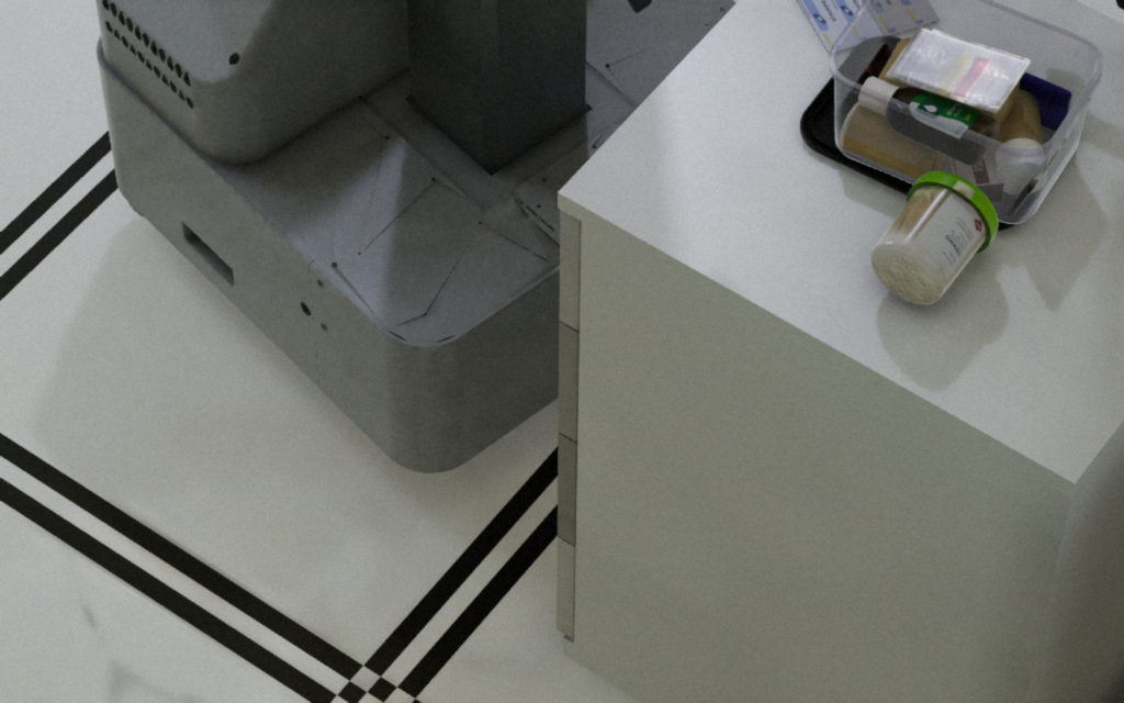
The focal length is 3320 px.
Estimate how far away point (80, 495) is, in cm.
308.9
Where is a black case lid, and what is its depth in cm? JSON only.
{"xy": [812, 131], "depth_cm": 250.7}
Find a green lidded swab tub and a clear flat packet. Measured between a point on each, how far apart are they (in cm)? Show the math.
Green lidded swab tub: at (936, 224), depth ≈ 237.9 cm
Clear flat packet: at (965, 80), depth ≈ 245.2 cm
Offset across the image ≈ 11.3 cm
Depth offset = 245.2 - 237.9 = 7.3 cm
Straight-line distance = √(offset across the image² + depth offset²) = √(11.3² + 7.3²) = 13.5 cm
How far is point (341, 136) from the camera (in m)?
3.018
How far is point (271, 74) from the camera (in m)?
2.931
